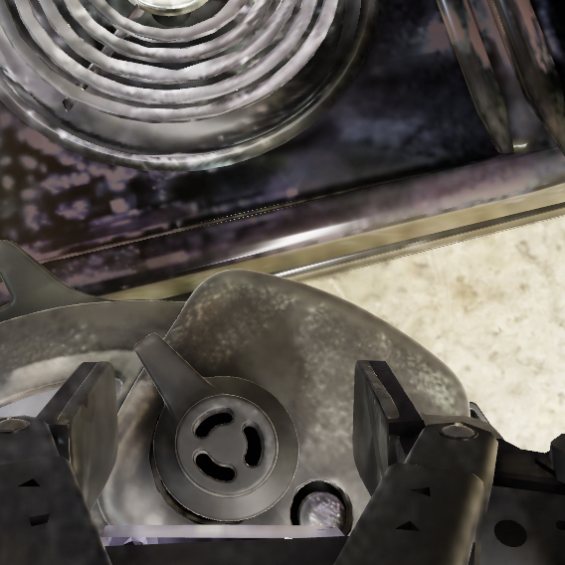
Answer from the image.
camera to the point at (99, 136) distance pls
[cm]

41.9 cm

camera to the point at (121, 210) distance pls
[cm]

39.0 cm

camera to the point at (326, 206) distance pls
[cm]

39.5 cm

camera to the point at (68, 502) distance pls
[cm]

8.5 cm

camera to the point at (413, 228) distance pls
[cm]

41.8 cm

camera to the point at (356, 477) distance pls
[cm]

18.1 cm

